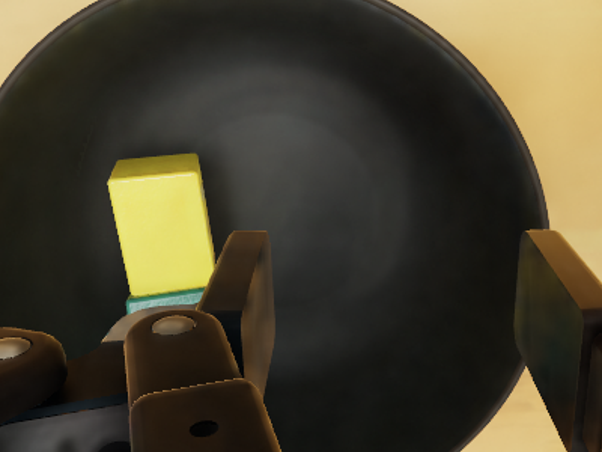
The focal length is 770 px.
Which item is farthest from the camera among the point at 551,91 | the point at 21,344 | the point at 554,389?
the point at 551,91

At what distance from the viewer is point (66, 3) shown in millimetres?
267

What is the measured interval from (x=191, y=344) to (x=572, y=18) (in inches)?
8.48

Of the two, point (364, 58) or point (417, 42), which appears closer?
point (417, 42)

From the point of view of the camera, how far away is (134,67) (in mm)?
252

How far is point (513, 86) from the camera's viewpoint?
0.265m

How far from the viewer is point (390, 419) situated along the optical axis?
0.267 m

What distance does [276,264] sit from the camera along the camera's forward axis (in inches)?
11.24

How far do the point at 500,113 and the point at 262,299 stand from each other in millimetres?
106

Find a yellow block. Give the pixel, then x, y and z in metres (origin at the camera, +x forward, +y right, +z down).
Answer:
(148, 201), at (0.247, -0.048, -0.008)

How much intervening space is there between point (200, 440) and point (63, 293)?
0.718 ft

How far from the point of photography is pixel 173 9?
228mm

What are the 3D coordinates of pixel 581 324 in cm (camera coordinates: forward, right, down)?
(9.9, 3.7, 1.3)

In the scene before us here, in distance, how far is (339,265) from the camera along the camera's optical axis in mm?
284

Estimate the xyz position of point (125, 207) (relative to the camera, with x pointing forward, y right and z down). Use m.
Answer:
(0.247, -0.055, -0.006)

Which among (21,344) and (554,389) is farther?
(554,389)

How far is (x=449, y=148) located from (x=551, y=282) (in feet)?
0.480

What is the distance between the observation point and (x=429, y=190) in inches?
10.54
